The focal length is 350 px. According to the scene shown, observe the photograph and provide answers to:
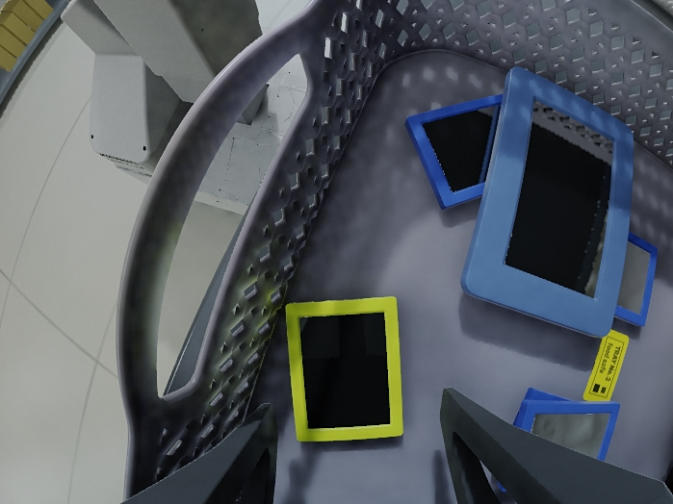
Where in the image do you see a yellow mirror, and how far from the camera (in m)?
[330,361], 0.124 m

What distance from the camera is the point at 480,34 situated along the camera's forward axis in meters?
0.13

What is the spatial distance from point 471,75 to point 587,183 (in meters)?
0.07

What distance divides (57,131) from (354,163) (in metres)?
1.59

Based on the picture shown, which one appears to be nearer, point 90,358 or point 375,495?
point 375,495

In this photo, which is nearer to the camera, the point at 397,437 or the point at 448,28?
the point at 397,437

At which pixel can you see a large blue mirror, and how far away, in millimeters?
(566, 154), 124 millimeters

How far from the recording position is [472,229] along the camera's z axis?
0.13 meters

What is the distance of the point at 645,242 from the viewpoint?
123mm

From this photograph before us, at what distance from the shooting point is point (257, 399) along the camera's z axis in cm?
12.8

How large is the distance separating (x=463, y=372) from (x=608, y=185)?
10.6 cm

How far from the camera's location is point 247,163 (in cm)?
77.2

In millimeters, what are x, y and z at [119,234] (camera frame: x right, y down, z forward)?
(-725, -60, 1022)

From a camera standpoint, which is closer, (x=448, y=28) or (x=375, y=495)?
(x=375, y=495)

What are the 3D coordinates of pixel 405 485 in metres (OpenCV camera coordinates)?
(0.028, 0.097, 0.122)

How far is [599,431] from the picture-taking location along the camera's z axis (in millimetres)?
110

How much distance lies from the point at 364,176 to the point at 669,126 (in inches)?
6.34

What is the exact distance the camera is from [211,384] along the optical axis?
9.5 cm

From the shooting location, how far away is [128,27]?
1.309 ft

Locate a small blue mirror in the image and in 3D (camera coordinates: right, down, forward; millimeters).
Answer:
(462, 164), at (50, -35, 131)
